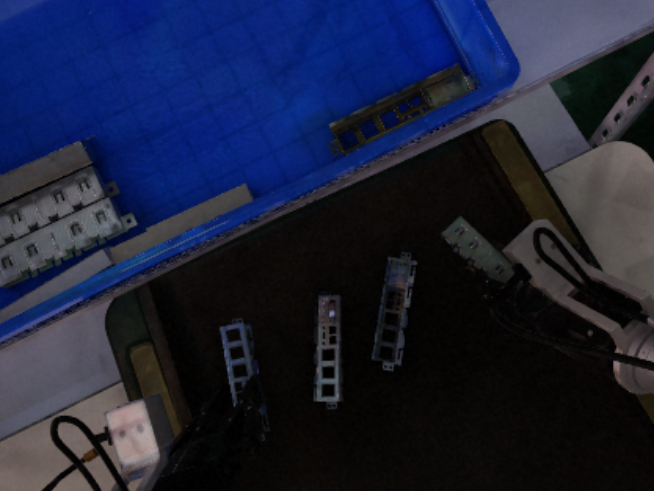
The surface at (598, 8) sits 584 millimeters from the camera.
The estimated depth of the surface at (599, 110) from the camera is 1551 millimeters.
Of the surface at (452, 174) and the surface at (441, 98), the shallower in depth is the surface at (441, 98).
